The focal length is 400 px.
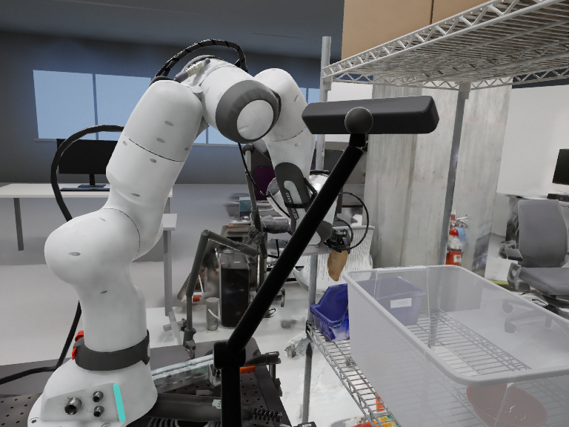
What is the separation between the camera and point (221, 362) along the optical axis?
58.1 cm

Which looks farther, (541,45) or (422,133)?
(541,45)

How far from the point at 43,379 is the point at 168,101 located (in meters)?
0.771

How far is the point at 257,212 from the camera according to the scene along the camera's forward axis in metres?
1.097

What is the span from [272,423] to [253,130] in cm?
59.4

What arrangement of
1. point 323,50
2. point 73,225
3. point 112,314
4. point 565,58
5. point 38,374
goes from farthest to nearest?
point 323,50 > point 38,374 > point 565,58 > point 112,314 > point 73,225

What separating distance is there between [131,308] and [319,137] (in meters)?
0.755

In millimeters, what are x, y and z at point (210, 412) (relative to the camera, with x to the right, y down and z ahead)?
(-145, 392, 789)

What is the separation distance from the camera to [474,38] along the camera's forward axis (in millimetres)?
767

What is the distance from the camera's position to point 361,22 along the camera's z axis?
0.983m

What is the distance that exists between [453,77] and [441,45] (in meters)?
0.475

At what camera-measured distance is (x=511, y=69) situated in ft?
3.460

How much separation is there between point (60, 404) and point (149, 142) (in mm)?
494

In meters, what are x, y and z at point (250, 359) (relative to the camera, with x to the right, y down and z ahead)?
(-0.084, 0.367, 1.001)

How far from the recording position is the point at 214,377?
94.7 centimetres

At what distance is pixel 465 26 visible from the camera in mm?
668

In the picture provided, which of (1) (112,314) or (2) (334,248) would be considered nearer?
(1) (112,314)

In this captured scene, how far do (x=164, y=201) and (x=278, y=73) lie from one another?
0.309 metres

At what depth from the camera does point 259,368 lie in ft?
3.362

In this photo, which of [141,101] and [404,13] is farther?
[404,13]

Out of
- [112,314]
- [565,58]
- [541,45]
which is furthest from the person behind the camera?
[565,58]

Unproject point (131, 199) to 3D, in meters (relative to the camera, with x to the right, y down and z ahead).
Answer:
(-0.256, -0.023, 0.668)

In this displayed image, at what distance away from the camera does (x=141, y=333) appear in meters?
0.747
